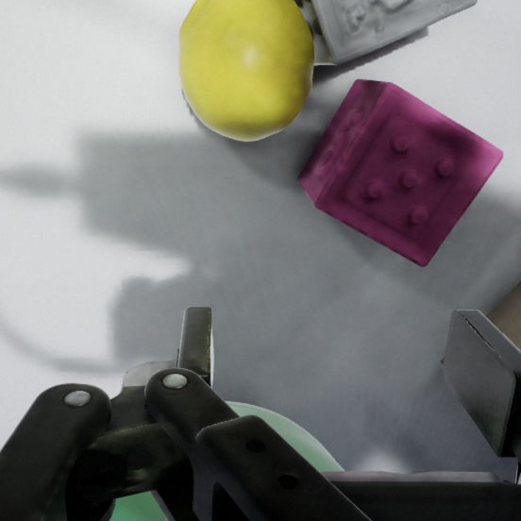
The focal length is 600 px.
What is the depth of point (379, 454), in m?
0.335
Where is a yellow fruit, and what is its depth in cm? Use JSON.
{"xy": [251, 67], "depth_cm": 21.3}
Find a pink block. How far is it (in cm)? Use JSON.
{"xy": [439, 167], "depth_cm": 23.0}
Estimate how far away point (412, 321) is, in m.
0.309
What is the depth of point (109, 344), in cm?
30.9
